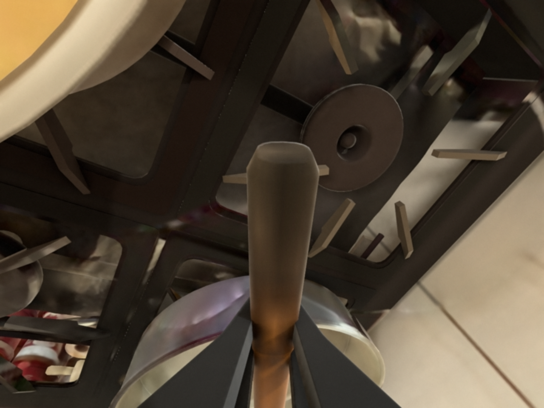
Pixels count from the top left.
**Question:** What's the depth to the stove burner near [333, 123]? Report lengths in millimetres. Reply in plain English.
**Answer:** Measured from the camera, the stove burner near [333, 123] is 256 millimeters away.

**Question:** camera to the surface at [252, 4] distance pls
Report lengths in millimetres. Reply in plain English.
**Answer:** Relative to the camera, the surface at [252, 4] sits at a depth of 174 millimeters.

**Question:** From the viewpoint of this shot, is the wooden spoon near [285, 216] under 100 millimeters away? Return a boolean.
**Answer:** true

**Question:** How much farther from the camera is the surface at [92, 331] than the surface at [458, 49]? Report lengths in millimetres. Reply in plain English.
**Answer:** The surface at [92, 331] is more remote from the camera than the surface at [458, 49] by 79 millimeters.

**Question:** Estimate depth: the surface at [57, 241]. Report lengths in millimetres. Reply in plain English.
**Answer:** The photo places the surface at [57, 241] at a depth of 229 millimeters.

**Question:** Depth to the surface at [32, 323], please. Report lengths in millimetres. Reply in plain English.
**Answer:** By my estimate, the surface at [32, 323] is 262 millimeters from the camera.

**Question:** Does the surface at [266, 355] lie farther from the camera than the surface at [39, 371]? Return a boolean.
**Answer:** false

